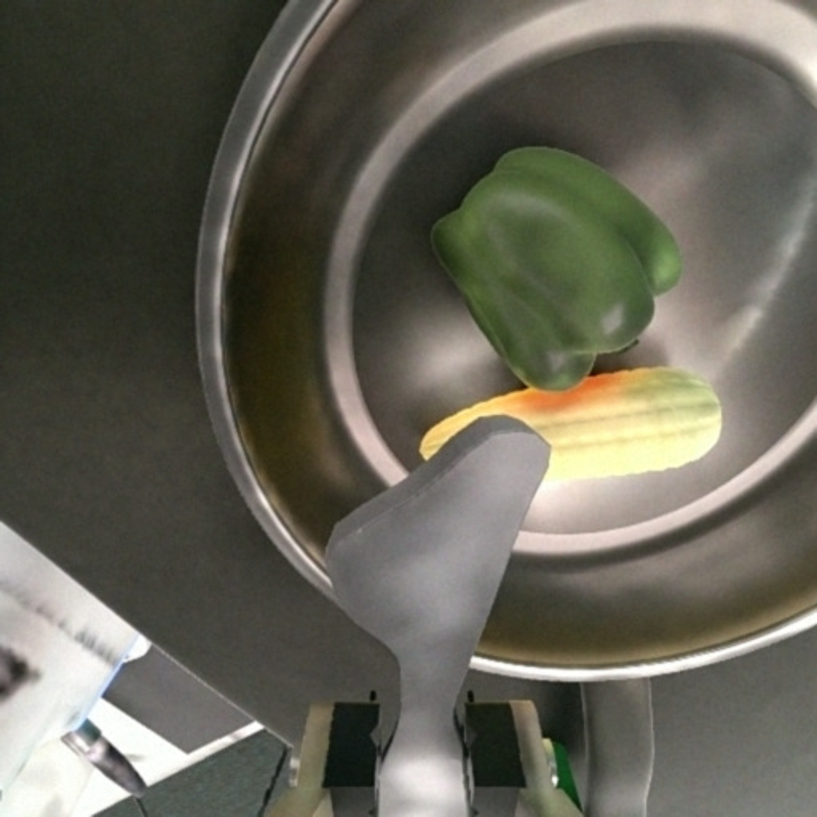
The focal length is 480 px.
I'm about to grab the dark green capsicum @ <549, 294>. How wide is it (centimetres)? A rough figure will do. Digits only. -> 5
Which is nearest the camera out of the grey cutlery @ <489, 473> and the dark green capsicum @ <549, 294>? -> grey cutlery
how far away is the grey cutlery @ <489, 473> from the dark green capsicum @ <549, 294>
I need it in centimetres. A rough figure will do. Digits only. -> 6
